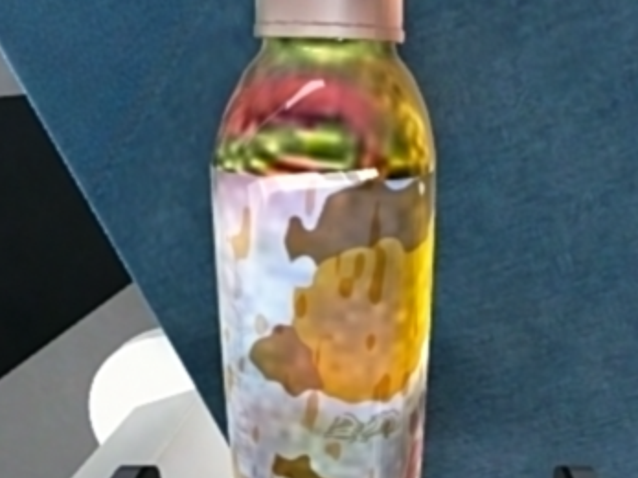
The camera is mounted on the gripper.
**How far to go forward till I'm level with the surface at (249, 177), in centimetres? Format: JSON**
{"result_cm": 2.5}

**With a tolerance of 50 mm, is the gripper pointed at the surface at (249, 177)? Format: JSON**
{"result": false}

